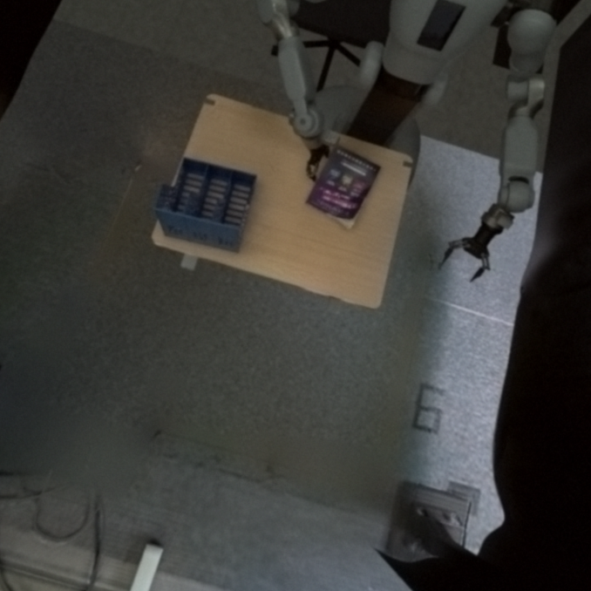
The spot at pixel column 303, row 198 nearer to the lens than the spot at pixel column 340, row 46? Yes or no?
yes
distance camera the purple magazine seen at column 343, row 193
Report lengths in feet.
about 6.0 feet
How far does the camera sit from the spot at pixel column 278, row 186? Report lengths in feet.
about 5.9 feet
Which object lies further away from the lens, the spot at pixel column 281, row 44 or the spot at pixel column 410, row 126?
the spot at pixel column 410, row 126
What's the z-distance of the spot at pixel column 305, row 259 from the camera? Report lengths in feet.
about 5.8 feet
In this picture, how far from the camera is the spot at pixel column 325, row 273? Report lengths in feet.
about 5.8 feet
